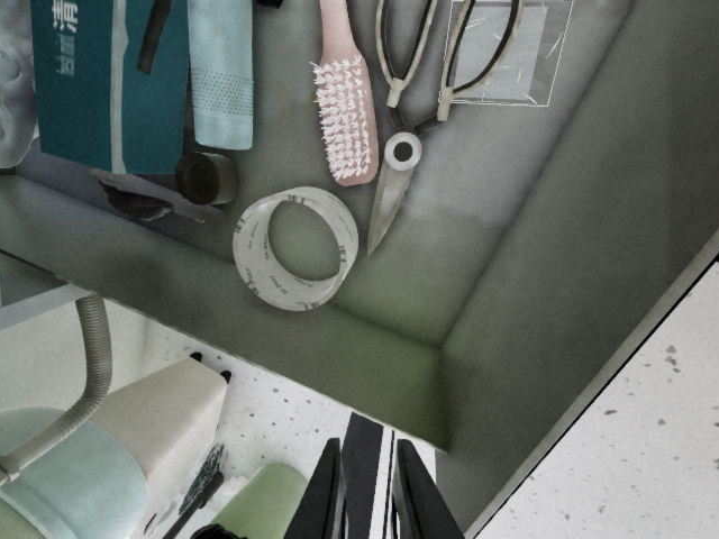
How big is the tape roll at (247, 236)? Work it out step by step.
Physical span ≈ 8.6 cm
Edges: (237, 268), (356, 232)
Span in pixels = √((356 − 237)² + (268 − 232)²) = 124 px
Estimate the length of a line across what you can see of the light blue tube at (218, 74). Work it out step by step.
Physical span ≈ 3.5 cm
Edges: (191, 75), (251, 73)
Span in pixels = √((251 − 191)² + (75 − 73)²) = 60 px
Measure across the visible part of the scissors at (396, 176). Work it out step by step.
Physical span ≈ 7.3 cm
Edges: (380, 241), (407, 132)
Span in pixels = √((407 − 380)² + (241 − 132)²) = 112 px
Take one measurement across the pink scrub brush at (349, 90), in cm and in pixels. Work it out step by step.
Physical span ≈ 3.4 cm
Edges: (317, 95), (370, 88)
Span in pixels = √((370 − 317)² + (95 − 88)²) = 53 px
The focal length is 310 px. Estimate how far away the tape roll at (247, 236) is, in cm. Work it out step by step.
Depth = focal length × physical span ÷ span in pixels = 310 × 8.6 ÷ 124 = 21.5 cm
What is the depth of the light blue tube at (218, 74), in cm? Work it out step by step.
Depth = focal length × physical span ÷ span in pixels = 310 × 3.5 ÷ 60 = 18.1 cm
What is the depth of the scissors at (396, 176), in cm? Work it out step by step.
Depth = focal length × physical span ÷ span in pixels = 310 × 7.3 ÷ 112 = 20.2 cm
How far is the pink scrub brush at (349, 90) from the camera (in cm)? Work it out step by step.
Depth = focal length × physical span ÷ span in pixels = 310 × 3.4 ÷ 53 = 19.9 cm
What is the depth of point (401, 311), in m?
0.247
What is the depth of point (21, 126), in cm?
22.1
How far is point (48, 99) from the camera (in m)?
0.190
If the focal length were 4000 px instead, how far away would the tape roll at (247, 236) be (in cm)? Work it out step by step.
Depth = focal length × physical span ÷ span in pixels = 4000 × 8.6 ÷ 124 = 277.4 cm
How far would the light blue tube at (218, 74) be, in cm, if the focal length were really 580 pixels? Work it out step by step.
Depth = focal length × physical span ÷ span in pixels = 580 × 3.5 ÷ 60 = 33.8 cm
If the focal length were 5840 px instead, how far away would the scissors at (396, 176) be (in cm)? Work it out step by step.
Depth = focal length × physical span ÷ span in pixels = 5840 × 7.3 ÷ 112 = 380.6 cm
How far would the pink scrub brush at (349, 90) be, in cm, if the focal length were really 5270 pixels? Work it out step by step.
Depth = focal length × physical span ÷ span in pixels = 5270 × 3.4 ÷ 53 = 338.1 cm
